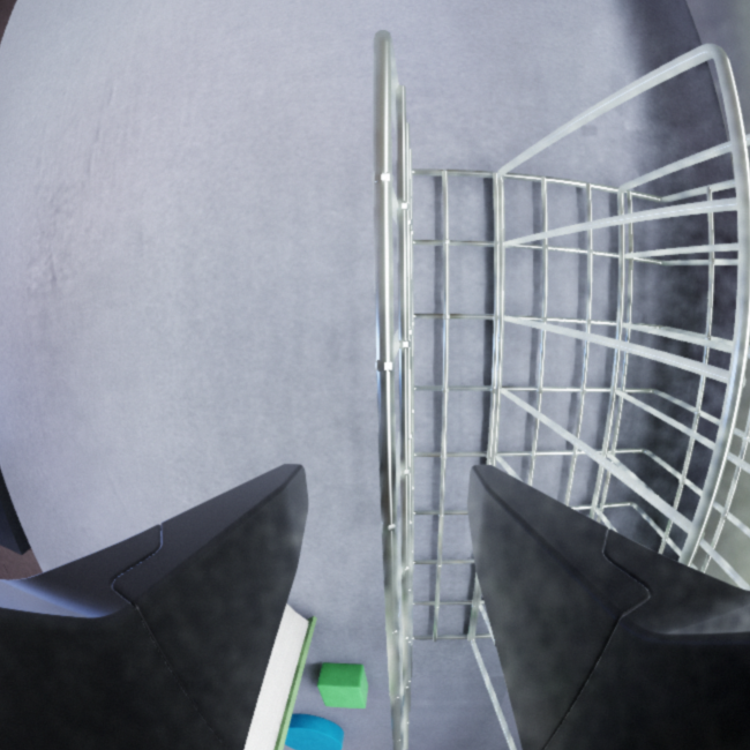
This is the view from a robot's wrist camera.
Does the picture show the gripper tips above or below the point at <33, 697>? above
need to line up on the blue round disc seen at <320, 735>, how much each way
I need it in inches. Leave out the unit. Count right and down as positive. (-2.3, 10.5)
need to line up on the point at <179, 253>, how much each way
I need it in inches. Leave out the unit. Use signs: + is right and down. (-3.8, -2.3)
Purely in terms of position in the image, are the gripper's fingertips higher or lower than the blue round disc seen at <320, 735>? higher
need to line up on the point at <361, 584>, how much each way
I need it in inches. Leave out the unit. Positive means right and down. (-0.7, 4.3)
